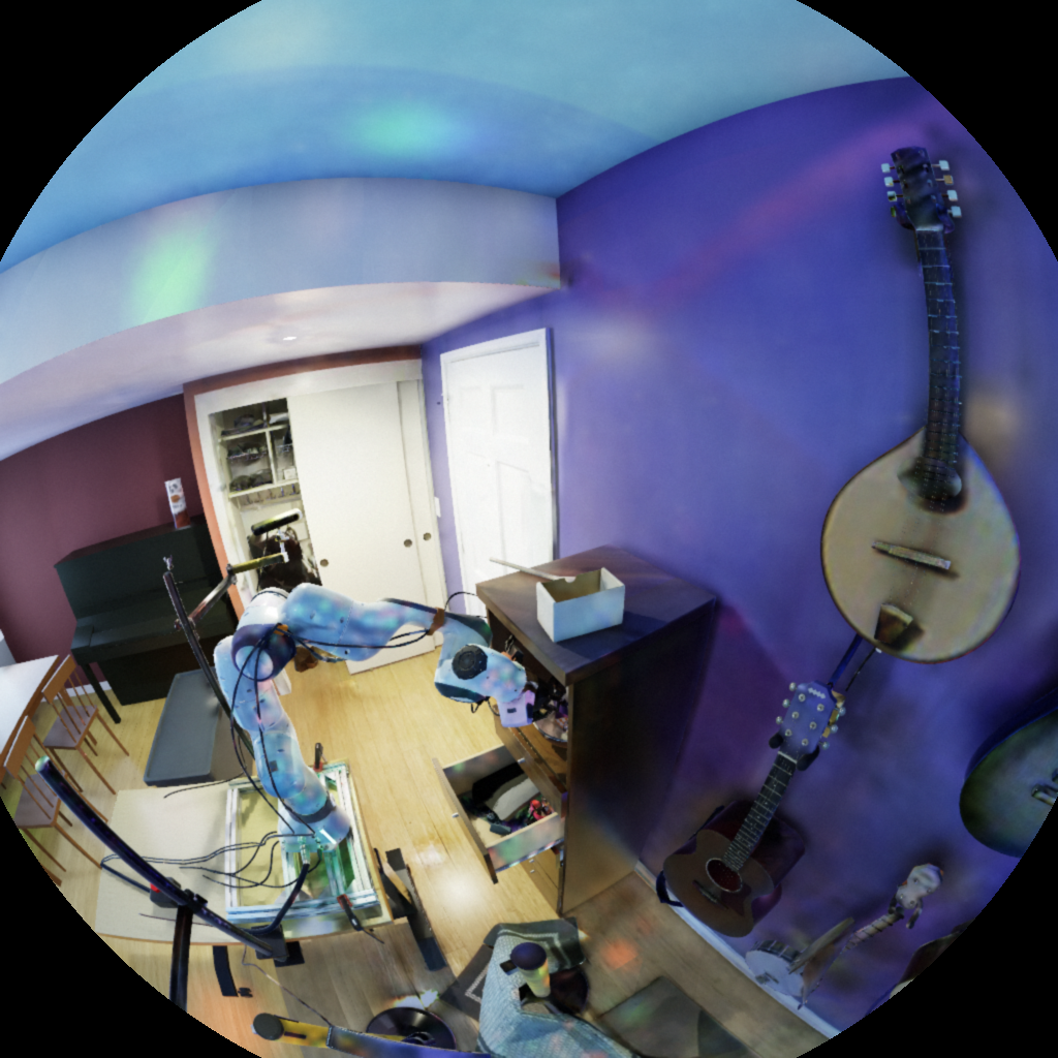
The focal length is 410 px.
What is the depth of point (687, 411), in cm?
80.7
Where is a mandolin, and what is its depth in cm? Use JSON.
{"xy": [933, 512], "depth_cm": 34.5}
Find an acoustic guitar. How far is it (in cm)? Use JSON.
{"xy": [757, 846], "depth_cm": 62.4}
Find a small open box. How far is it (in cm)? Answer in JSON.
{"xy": [562, 615], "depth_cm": 69.1}
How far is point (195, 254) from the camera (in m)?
0.563
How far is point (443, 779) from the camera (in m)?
0.944
